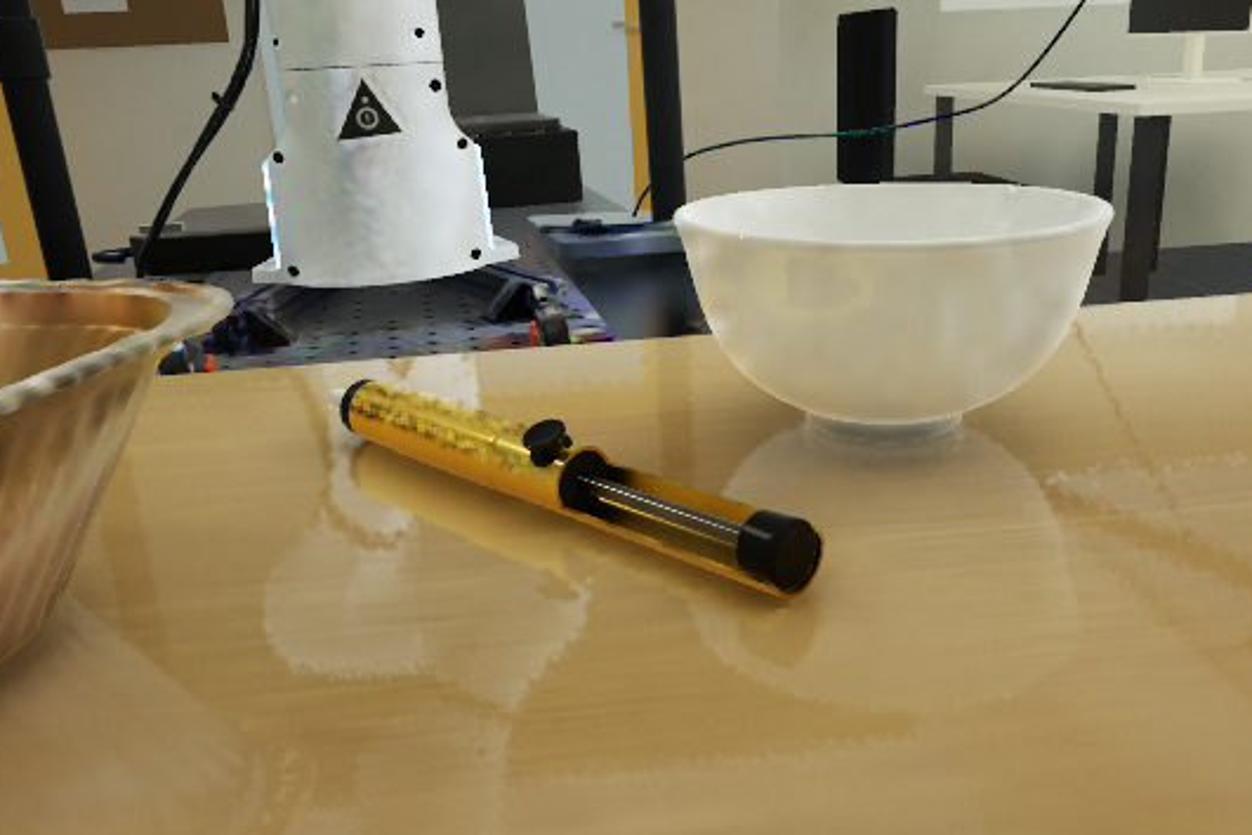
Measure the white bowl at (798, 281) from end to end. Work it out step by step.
Actual size ≈ 10.2 cm
Edge pixels: (703, 312), (1076, 312)
Size in the image = 1076 − 703 = 373 px
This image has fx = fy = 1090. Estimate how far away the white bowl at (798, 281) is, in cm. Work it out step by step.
Distance from the camera = focal length × actual size / size in the image = 1090 × 10.2 / 373 = 29.8 cm
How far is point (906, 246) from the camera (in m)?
0.26
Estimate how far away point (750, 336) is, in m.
0.30
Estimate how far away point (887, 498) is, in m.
0.28
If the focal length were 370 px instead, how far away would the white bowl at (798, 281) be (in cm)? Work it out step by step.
Distance from the camera = focal length × actual size / size in the image = 370 × 10.2 / 373 = 10.1 cm
